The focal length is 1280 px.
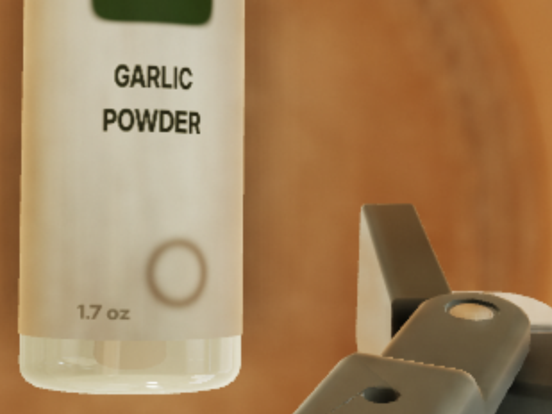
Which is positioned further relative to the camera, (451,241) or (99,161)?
(451,241)

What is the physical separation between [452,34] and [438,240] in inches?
1.76

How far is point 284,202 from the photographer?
0.27 metres

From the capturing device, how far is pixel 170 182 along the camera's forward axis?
231 mm

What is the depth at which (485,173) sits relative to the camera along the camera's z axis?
0.28 metres

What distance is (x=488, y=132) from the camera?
0.28m

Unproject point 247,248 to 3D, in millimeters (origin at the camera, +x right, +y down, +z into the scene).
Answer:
(-6, 9, 273)

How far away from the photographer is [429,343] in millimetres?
123

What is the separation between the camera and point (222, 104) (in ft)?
0.78

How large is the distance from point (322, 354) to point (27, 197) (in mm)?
74

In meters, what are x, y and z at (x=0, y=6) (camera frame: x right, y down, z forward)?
(-0.058, -0.043, 0.269)

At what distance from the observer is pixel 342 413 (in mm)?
101

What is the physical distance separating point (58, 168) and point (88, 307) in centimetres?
2.6

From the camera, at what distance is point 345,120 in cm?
27.7

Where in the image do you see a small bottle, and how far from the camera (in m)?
(154, 50), 0.230 m
